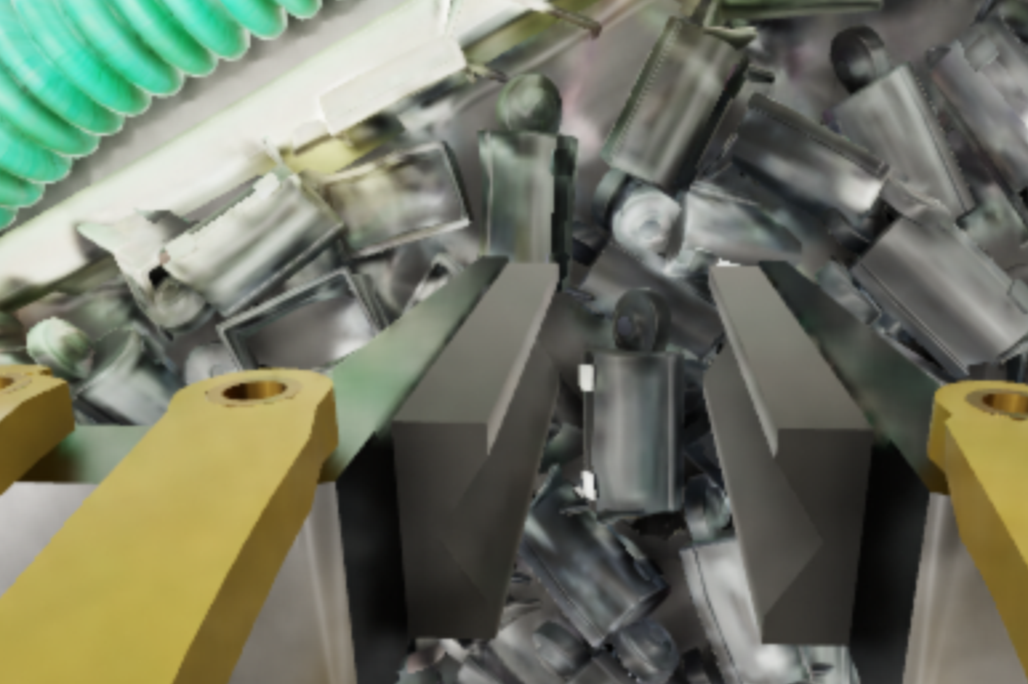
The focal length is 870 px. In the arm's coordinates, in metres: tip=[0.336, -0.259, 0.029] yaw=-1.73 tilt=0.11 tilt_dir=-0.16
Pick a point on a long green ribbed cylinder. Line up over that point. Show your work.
Long green ribbed cylinder: at (185, 3)
Where the gripper would land: (632, 322)
Error right in the picture ≈ -0.075 m
Error up in the picture ≈ 0.050 m
Picture right, in the arm's axes = (cos(yaw), sin(yaw)) = (cos(-1.73), sin(-1.73)) = (-0.159, -0.987)
Picture up, in the arm's axes = (-sin(yaw), cos(yaw)) = (0.987, -0.159)
Move = error right · picture right + error up · picture up = -0.075 · (-0.159, -0.987) + 0.050 · (0.987, -0.159) = (0.061, 0.066) m
Goal = tip + move = (0.336, -0.259) + (0.061, 0.066) = (0.397, -0.193) m
Distance to move = √(0.061² + 0.066²) = 0.090 m
Lined up to begin with (within 0.02 m)? 0.090 ≥ 0.02, so no
